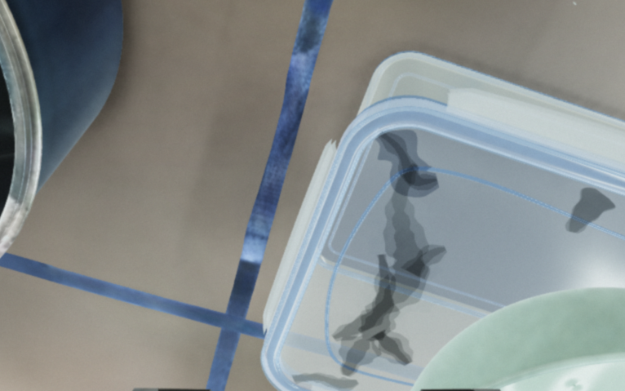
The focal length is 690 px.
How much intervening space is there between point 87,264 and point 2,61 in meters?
0.18

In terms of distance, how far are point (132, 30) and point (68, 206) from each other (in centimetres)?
9.7

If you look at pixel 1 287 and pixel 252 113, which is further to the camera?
pixel 1 287

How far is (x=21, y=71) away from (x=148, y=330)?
0.20 m

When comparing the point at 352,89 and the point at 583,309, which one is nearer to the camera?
the point at 583,309

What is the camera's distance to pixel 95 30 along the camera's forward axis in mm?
236

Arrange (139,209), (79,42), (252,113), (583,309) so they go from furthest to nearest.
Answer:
1. (139,209)
2. (252,113)
3. (79,42)
4. (583,309)

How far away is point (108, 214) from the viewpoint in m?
0.32

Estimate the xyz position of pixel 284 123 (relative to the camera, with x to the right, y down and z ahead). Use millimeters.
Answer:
(-12, -30, 287)

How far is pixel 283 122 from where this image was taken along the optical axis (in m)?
0.29

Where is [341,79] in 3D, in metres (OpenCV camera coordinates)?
(0.012, -0.046, 0.275)

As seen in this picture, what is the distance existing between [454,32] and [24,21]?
152 mm

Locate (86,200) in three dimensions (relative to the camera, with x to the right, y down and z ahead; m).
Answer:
(-0.106, 0.002, 0.318)

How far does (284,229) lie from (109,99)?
96 millimetres

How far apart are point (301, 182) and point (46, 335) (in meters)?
0.17

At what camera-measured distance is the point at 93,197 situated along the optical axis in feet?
1.04

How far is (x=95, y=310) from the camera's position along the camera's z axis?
354 millimetres

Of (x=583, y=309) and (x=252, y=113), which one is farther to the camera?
(x=252, y=113)

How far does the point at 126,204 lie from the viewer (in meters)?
0.32

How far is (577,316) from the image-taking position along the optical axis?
179 mm

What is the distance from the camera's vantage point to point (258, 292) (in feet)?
1.11

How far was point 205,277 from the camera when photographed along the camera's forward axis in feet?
1.10

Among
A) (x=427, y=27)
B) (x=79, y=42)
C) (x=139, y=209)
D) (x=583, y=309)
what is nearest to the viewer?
(x=583, y=309)
